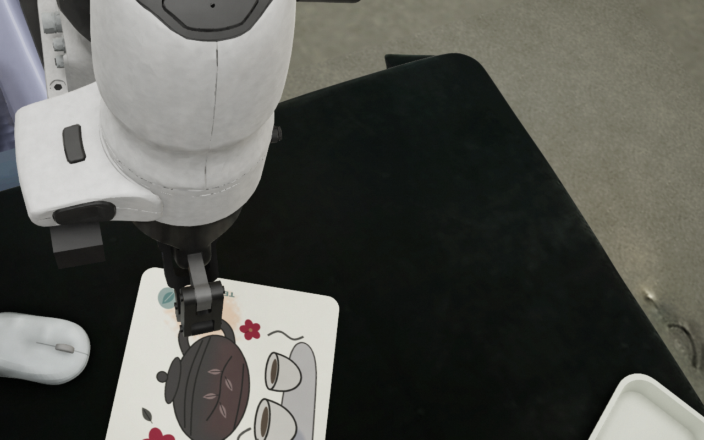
The distance between the camera and the white mouse at 54,360 comes out to 30 inches.
Point 396,381 sits 33 inches from the camera.
Point 22,64 sits 51 inches from the camera.
The estimated depth of point 23,129 from the camera is 17 inches.
